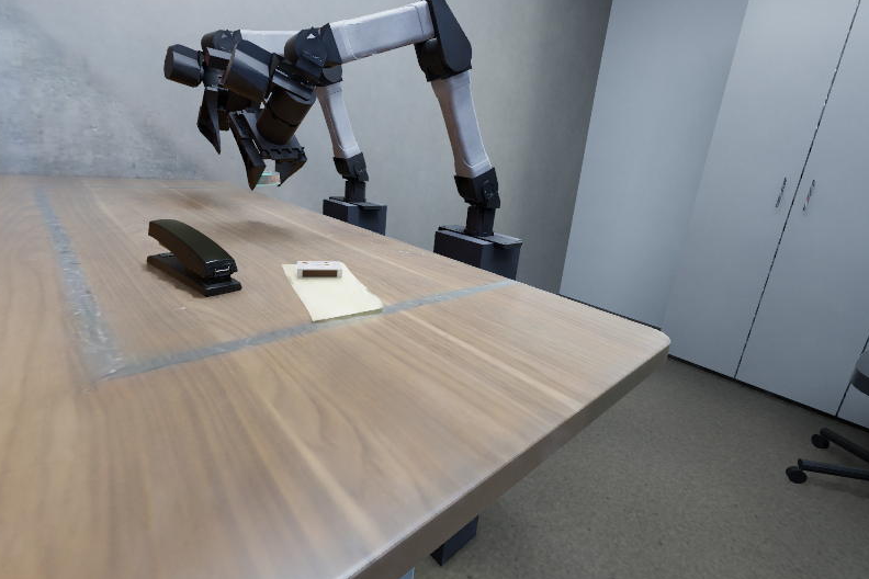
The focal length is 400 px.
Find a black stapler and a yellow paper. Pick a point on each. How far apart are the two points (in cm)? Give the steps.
Black stapler: at (183, 262), depth ≈ 43.8 cm
Yellow paper: at (313, 294), depth ≈ 45.2 cm
Gap in the image plane ≈ 14.1 cm
Depth gap = 45.2 - 43.8 = 1.4 cm
Distance = sqrt(gap in the image plane^2 + depth gap^2) = sqrt(14.1^2 + 1.4^2) = 14.2 cm
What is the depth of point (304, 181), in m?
1.638
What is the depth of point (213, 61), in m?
0.782
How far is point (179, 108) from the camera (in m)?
1.292
